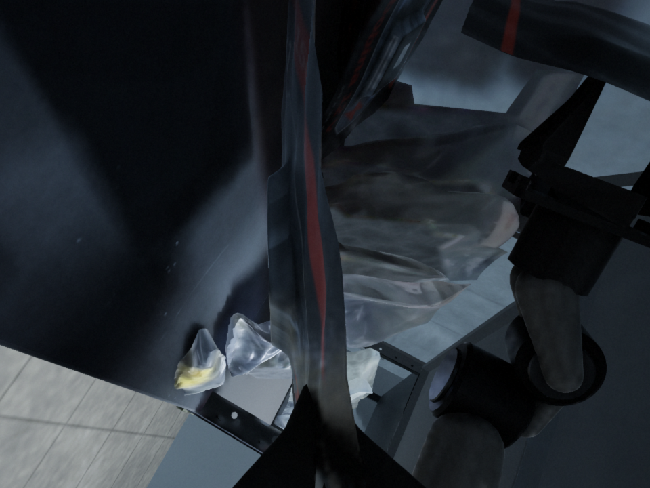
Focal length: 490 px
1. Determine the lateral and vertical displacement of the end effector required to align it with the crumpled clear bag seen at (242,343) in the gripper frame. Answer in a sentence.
The alignment correction needed for the crumpled clear bag seen at (242,343) in the tool frame is 61 mm to the left and 187 mm down.
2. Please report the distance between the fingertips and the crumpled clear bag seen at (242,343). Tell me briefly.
Approximately 352 mm.
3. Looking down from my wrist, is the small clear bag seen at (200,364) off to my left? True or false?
true
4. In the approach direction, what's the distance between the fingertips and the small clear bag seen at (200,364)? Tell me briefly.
About 212 mm.
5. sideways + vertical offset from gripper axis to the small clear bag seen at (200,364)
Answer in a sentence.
The gripper should go 87 mm to the left and 152 mm down.
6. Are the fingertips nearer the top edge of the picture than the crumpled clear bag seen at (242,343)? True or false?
False.
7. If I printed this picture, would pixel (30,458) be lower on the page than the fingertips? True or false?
True.
